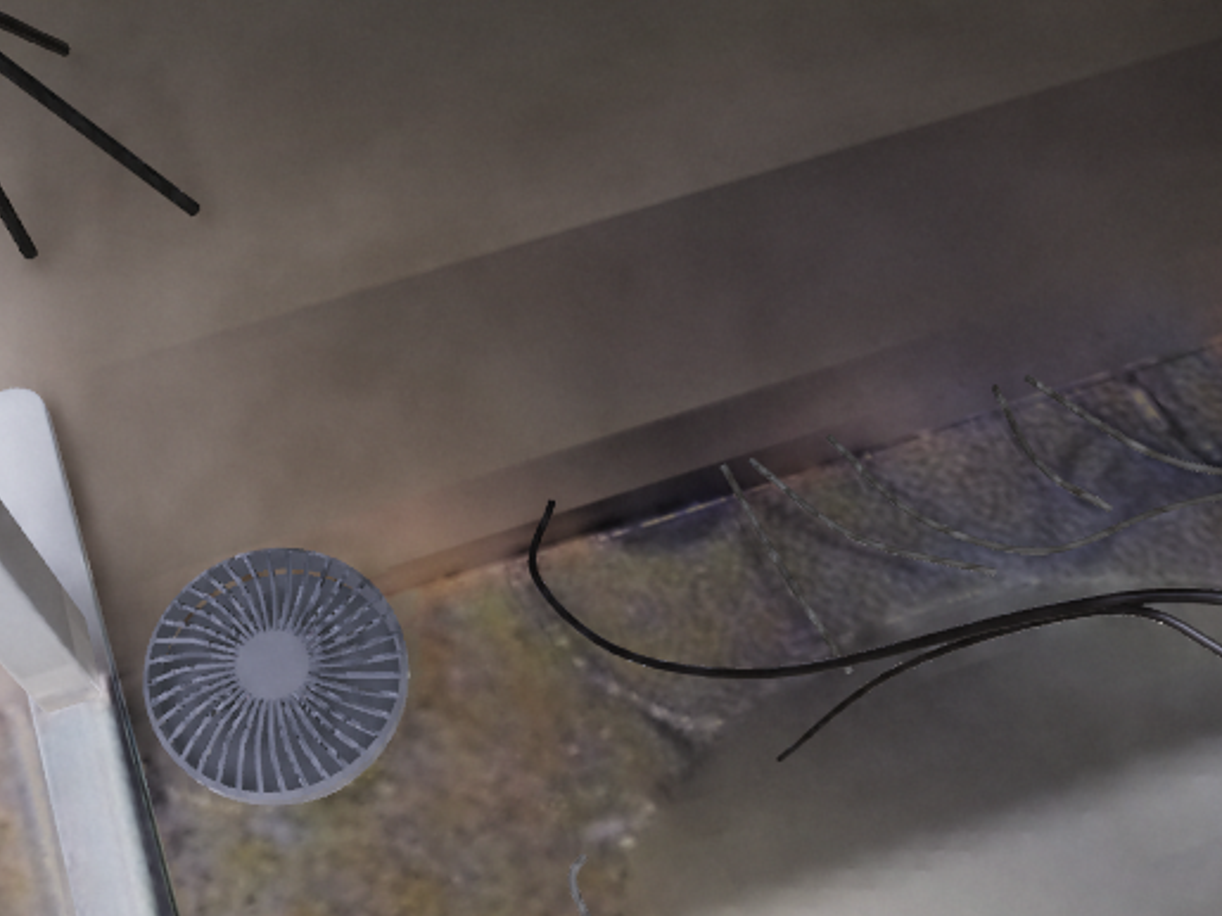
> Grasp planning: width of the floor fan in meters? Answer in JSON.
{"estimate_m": 0.209}
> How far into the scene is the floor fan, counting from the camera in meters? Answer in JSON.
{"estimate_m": 0.945}
